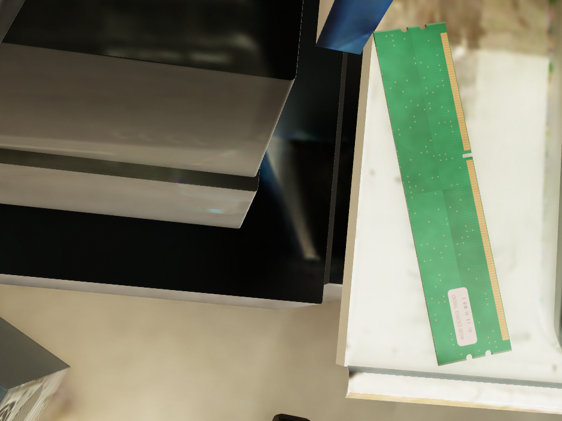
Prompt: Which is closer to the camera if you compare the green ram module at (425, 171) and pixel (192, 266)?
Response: The green ram module at (425, 171)

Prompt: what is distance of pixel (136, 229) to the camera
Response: About 63.5 centimeters

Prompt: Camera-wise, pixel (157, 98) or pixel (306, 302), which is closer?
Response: Pixel (157, 98)

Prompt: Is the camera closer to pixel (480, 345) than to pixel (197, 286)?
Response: Yes

